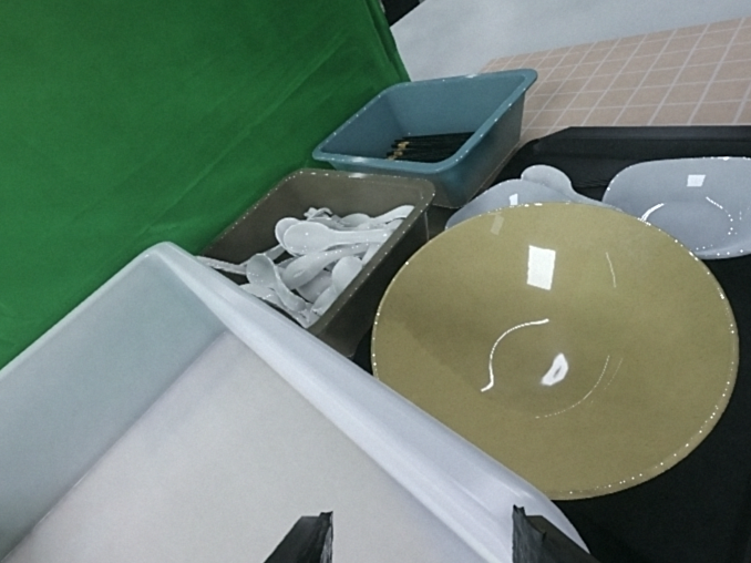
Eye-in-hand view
Input: need to line up on the white spoon at x=318, y=239, how much each way
(in cm) Roughly is fine. Tell me briefly.
Output: Move the gripper 9 centimetres to the left and 10 centimetres up.
Input: How far would the fingers have to move in a straight line to touch the spot at pixel x=325, y=260, in cm? Roughly is fine. Tell me briefly.
Output: The spot at pixel x=325, y=260 is 36 centimetres away.
Input: Is the spot at pixel x=363, y=470 rightward of where the gripper currently is? Reply YES or NO.
Output: NO
Input: Given the gripper's current pointing direction, how far ahead of the fingertips is the white spoon at x=318, y=239, in cm? Roughly is fine. Tell me briefly.
Output: Something like 37 centimetres.
